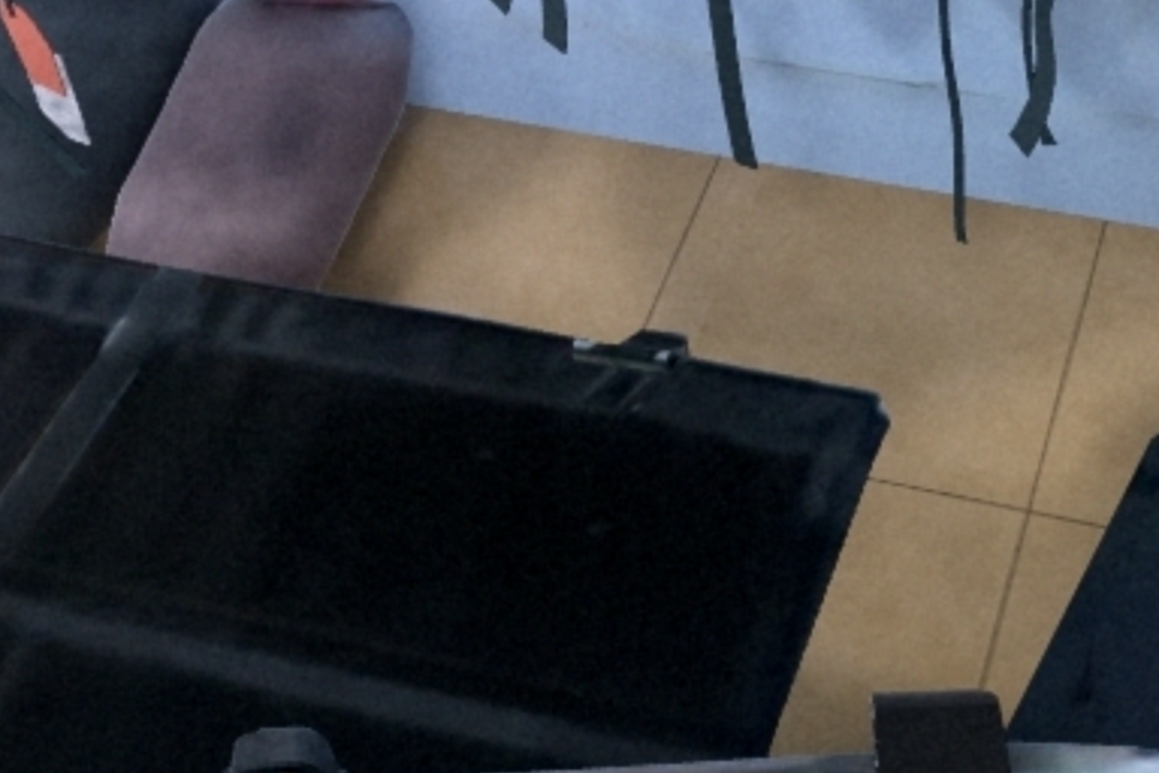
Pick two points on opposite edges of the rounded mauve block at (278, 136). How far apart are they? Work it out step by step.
Physical size: about 15.5 cm
Edges: (172, 85), (371, 182)
Size in pixels = sqrt((371 - 172)^2 + (182 - 85)^2) = 221 px
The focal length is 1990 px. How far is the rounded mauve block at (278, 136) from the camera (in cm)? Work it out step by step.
Depth = focal length * physical size / size in pixels = 1990 * 15.5 / 221 = 139.6 cm
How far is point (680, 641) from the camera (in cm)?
66.5
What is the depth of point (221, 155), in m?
1.377
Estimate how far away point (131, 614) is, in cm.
68.2
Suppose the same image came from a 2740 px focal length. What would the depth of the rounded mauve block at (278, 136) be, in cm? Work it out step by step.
Depth = focal length * physical size / size in pixels = 2740 * 15.5 / 221 = 192.2 cm
